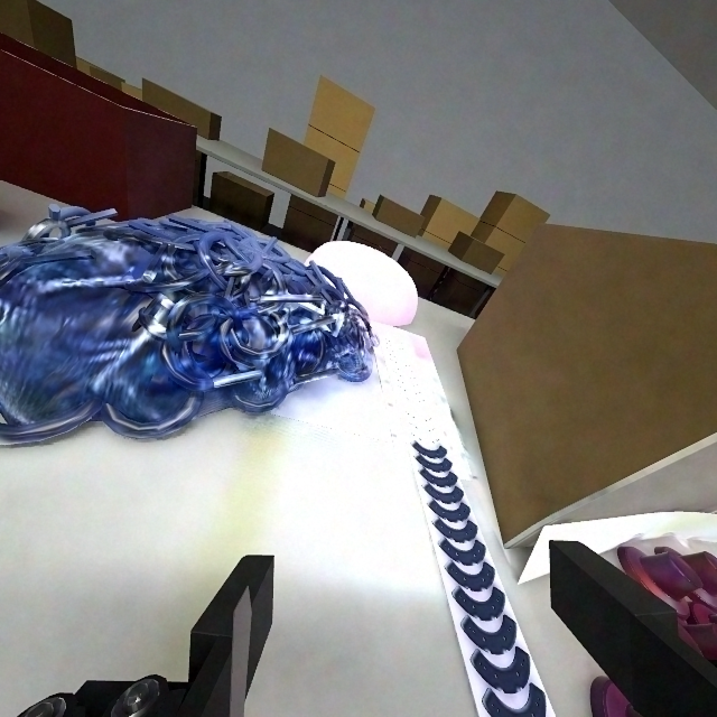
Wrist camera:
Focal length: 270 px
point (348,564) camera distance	0.229 m
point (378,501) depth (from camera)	0.286 m
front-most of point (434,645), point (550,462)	point (434,645)
